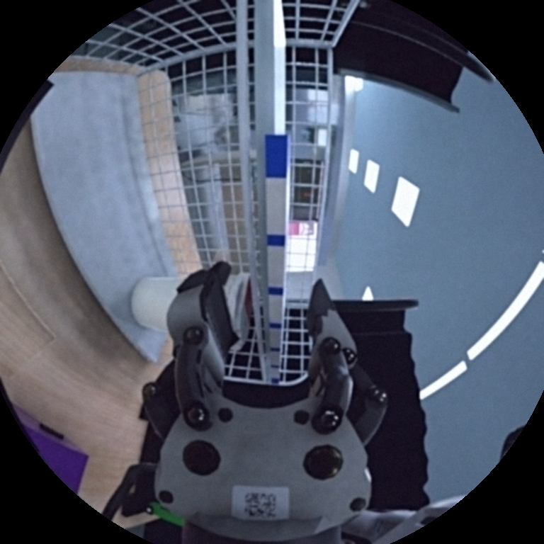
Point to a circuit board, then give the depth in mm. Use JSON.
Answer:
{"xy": [277, 233], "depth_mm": 74}

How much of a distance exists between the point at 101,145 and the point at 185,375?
236 millimetres

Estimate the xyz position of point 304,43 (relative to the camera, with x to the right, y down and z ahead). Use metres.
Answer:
(0.035, -0.240, 0.114)

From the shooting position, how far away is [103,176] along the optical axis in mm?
147

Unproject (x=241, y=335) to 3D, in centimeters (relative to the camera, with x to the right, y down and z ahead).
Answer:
(-3.3, 6.9, 21.3)

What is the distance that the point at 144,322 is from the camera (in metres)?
0.222

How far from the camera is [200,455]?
44mm

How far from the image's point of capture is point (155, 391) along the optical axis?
0.213ft

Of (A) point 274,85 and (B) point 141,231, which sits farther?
(B) point 141,231

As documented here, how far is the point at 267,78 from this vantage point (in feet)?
0.193

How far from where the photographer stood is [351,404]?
7.6 cm

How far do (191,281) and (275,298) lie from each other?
4.0 centimetres

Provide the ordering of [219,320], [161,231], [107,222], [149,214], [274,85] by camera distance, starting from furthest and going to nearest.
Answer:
[161,231] → [149,214] → [107,222] → [219,320] → [274,85]

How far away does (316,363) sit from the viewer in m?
0.086

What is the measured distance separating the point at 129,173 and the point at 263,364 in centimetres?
27.8

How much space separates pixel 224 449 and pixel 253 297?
0.103m

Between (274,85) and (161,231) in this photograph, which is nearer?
(274,85)

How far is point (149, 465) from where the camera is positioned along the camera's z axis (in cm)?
6.0
